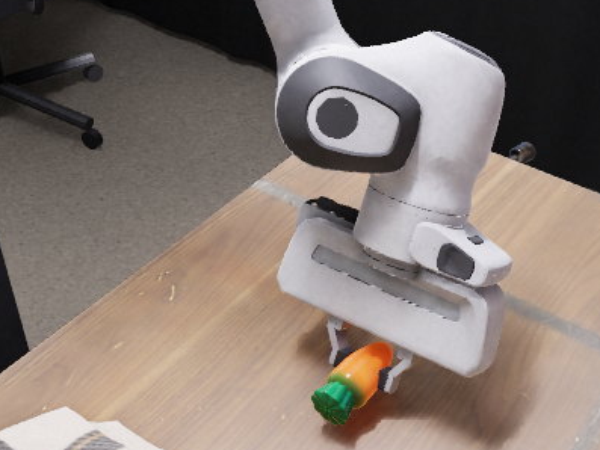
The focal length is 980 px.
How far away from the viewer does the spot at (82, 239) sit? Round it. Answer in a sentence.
The depth is 241 centimetres.
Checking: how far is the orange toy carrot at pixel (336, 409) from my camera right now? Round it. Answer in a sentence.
The orange toy carrot at pixel (336, 409) sits about 80 centimetres away.
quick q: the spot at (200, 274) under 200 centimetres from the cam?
yes
